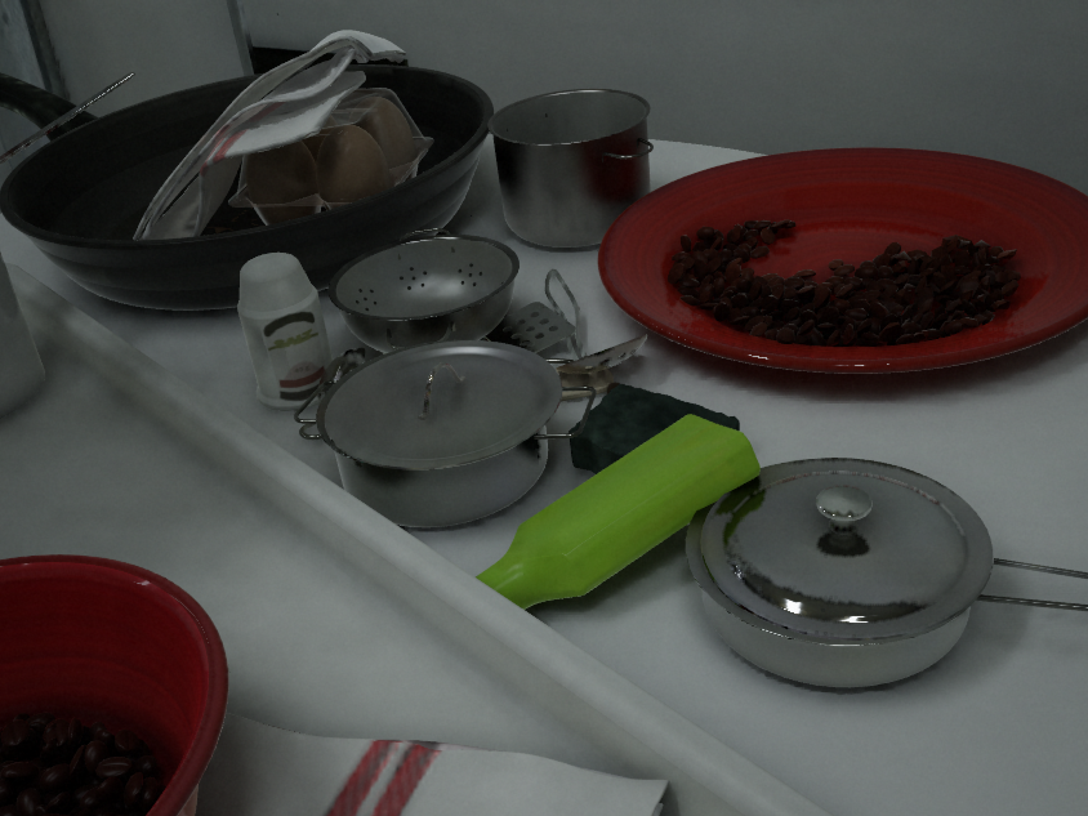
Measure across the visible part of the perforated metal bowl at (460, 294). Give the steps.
Actual size ≈ 9.2 cm
Edges: (331, 300), (515, 277)
Size in the image = √((515 − 331)² + (300 − 277)²) = 185 px
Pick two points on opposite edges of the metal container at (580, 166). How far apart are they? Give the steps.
Actual size ≈ 8.8 cm
Edges: (499, 177), (649, 158)
Size in the image = √((649 − 499)² + (177 − 158)²) = 151 px
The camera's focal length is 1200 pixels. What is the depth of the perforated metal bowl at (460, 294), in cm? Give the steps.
Depth = focal length × actual size ÷ size in the image = 1200 × 9.2 ÷ 185 = 59.7 cm
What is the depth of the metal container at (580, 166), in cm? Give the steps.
Depth = focal length × actual size ÷ size in the image = 1200 × 8.8 ÷ 151 = 69.9 cm
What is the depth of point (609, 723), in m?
0.36
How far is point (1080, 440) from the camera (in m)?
0.49
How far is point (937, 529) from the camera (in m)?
0.40
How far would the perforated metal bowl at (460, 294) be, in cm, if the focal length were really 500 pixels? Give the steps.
Depth = focal length × actual size ÷ size in the image = 500 × 9.2 ÷ 185 = 24.9 cm
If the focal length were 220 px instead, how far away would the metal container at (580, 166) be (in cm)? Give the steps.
Depth = focal length × actual size ÷ size in the image = 220 × 8.8 ÷ 151 = 12.8 cm
